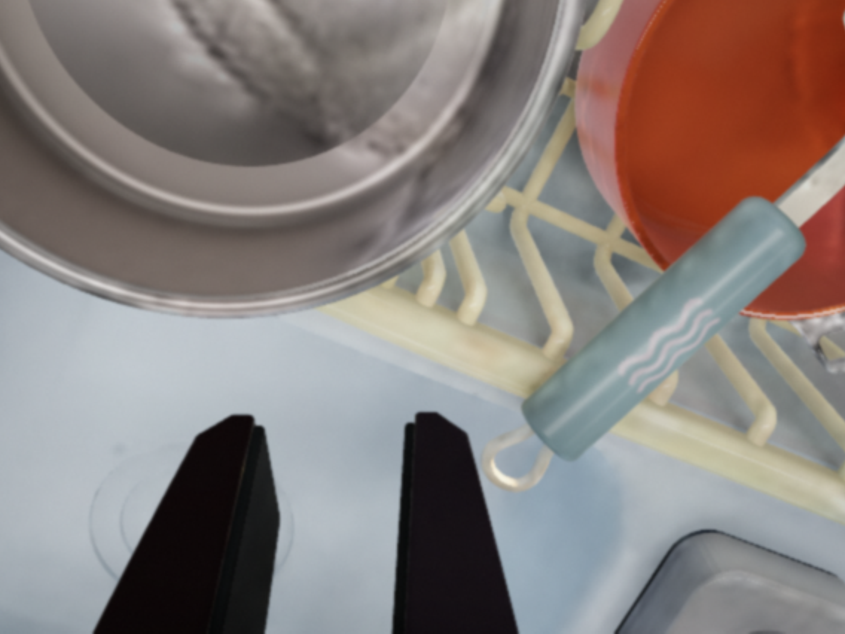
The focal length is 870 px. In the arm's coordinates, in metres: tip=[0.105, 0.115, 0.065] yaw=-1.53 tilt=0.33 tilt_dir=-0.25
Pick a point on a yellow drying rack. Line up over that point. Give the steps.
Yellow drying rack: at (381, 313)
Where the gripper would land: (328, 332)
Offset right in the picture: about 0.010 m
Offset up in the picture: about 0.011 m
Picture right, in the arm's axes = (cos(yaw), sin(yaw)) = (cos(-1.53), sin(-1.53)) = (0.041, -0.999)
Picture up, in the arm's axes = (-sin(yaw), cos(yaw)) = (0.999, 0.041)
Move = offset right * picture right + offset up * picture up = 0.010 * (0.041, -0.999) + 0.011 * (0.999, 0.041) = (0.011, -0.010) m
Target = tip + move = (0.105, 0.115) + (0.011, -0.010) = (0.116, 0.105) m
Length of the move = sqrt(0.011^2 + (-0.010)^2) = 0.015 m
Lined up before moving (within 0.02 m)? 0.015 < 0.02, so yes
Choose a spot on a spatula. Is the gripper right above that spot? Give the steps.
Spatula: at (692, 282)
Where the gripper would land: (328, 332)
Offset right in the picture: about 0.065 m
Offset up in the picture: about 0.019 m
Picture right, in the arm's axes = (cos(yaw), sin(yaw)) = (cos(-1.53), sin(-1.53)) = (0.041, -0.999)
Picture up, in the arm's axes = (-sin(yaw), cos(yaw)) = (0.999, 0.041)
Move = offset right * picture right + offset up * picture up = 0.065 * (0.041, -0.999) + 0.019 * (0.999, 0.041) = (0.022, -0.064) m
Target = tip + move = (0.105, 0.115) + (0.022, -0.064) = (0.127, 0.051) m
Length of the move = sqrt(0.022^2 + (-0.064)^2) = 0.068 m
Lined up (within 0.02 m)? 0.068 >= 0.02, so no
